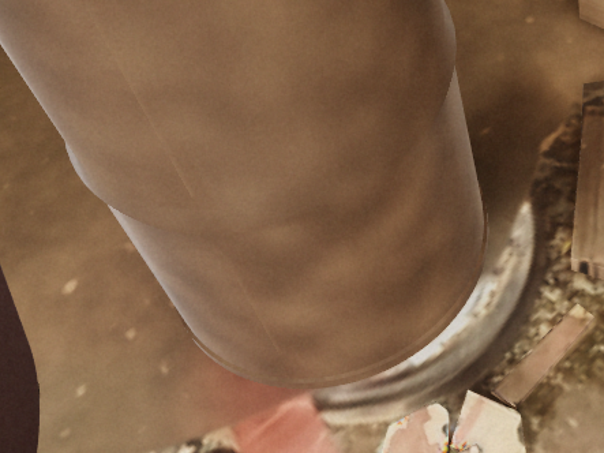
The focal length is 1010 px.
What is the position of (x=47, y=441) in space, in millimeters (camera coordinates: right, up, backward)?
(-273, -232, -1165)

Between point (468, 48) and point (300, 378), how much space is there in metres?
0.530

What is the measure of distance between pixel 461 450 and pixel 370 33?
1.495 ft

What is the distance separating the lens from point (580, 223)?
111.5 centimetres

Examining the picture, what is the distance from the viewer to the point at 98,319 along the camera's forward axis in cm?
124.5

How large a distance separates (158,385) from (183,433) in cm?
7.0

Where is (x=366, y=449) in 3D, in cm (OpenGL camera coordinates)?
(6.8, -22.8, -105.5)

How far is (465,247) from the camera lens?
3.549 feet

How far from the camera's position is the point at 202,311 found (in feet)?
3.439

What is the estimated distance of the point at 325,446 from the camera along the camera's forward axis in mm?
1070

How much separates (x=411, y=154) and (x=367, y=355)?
266 mm

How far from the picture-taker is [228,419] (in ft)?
3.672

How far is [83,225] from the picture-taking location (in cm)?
134.2

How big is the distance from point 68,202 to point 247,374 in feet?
1.302

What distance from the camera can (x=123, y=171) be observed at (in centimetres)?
86.1

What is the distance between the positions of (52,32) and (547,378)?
0.612 meters

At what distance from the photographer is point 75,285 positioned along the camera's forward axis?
1.286 metres

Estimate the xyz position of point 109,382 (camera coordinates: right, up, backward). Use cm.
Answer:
(-21.3, -17.4, -118.8)
